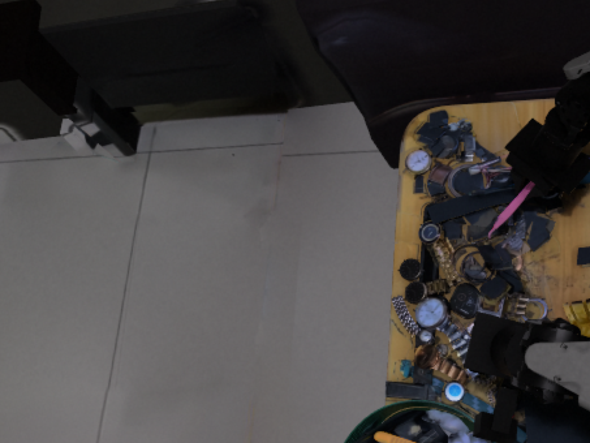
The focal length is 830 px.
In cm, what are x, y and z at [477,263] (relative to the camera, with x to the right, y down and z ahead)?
(27.1, 6.3, 122.9)

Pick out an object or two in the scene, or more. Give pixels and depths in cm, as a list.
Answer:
- dark grey strip (452,209): 125.6 cm
- large white-faced watch (430,318): 120.3 cm
- white cotton wool (456,435): 109.4 cm

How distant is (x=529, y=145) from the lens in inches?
42.74

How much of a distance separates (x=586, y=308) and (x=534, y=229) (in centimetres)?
14.0

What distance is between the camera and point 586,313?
1.16 m

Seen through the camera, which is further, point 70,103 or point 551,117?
point 70,103

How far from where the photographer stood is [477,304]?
1.21 meters

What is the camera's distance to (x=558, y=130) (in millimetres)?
1017

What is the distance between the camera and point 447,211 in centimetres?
125.6

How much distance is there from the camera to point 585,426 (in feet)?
3.63

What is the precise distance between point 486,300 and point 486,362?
291mm

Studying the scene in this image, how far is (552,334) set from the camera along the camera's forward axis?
2.544ft

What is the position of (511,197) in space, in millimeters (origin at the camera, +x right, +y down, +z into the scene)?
(324, -36, 1241)

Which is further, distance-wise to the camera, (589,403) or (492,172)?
(492,172)

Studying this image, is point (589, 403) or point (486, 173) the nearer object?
point (589, 403)

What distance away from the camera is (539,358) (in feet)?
2.51

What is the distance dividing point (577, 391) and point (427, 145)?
0.65 meters

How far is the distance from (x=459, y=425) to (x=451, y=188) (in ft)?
1.22
